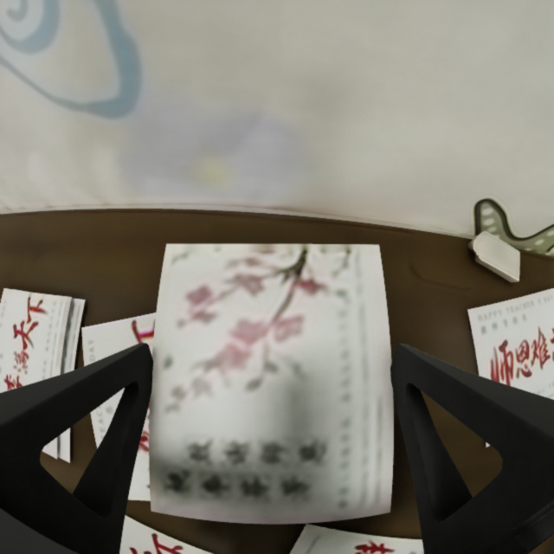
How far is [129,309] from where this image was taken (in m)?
0.154

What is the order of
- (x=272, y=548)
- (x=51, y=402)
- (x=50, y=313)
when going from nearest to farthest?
(x=51, y=402), (x=272, y=548), (x=50, y=313)

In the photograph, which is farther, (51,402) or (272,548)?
(272,548)

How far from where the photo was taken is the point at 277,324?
10.3 centimetres

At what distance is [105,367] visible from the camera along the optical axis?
0.212ft

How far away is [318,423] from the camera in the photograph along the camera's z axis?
0.090 metres

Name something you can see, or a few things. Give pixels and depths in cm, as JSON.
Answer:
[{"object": "white eraser", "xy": [502, 254], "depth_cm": 15.1}, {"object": "white greeting card", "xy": [69, 358], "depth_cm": 14.0}]

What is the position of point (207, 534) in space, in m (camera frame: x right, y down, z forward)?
(-0.039, 0.146, 0.108)

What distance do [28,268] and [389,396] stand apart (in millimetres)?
260

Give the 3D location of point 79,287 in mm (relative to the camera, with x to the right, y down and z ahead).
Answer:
(-136, 7, 160)

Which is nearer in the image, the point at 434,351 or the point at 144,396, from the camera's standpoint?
the point at 144,396

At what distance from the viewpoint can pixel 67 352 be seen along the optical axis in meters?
0.142

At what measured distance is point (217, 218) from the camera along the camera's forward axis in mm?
174

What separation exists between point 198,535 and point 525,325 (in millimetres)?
250

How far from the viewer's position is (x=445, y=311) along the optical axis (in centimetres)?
15.0

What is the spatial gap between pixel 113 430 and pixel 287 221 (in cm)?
14.5

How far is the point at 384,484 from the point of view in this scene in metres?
0.079

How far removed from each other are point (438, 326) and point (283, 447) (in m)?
0.116
